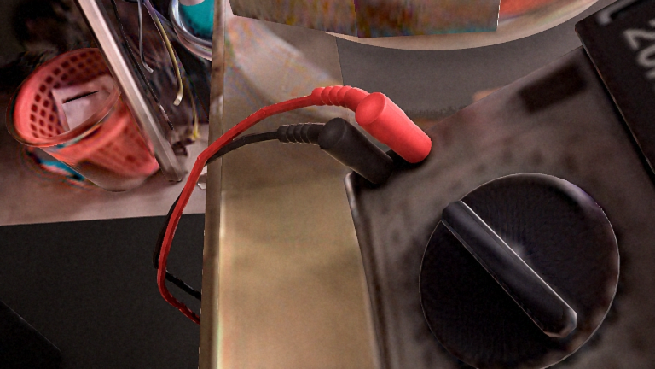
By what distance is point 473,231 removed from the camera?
0.138 metres

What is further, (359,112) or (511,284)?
(359,112)

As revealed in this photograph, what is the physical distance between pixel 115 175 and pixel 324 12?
4.006 ft

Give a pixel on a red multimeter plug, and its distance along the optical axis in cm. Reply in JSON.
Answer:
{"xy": [372, 114], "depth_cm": 15.4}

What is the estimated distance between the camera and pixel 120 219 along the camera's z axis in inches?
35.72

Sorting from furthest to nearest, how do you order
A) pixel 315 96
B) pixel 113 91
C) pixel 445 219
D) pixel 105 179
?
pixel 105 179
pixel 113 91
pixel 315 96
pixel 445 219

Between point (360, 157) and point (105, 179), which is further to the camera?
point (105, 179)

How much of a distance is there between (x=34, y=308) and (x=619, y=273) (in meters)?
0.858

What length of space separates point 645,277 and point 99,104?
1376 millimetres

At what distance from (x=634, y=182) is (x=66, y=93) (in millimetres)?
1392

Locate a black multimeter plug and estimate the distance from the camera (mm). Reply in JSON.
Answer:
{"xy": [343, 145], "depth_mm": 159}

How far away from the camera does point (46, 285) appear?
84.8 centimetres

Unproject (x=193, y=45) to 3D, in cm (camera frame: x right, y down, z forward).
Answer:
(-20.5, -21.2, 91.4)

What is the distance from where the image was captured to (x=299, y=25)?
0.202 meters

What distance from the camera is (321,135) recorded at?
0.164 meters

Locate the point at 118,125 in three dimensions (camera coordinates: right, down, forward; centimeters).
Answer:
(-43.1, -12.1, 123.5)

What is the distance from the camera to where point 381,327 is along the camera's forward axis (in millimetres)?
153

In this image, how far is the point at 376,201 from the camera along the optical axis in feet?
0.566

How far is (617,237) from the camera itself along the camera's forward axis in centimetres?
12.7
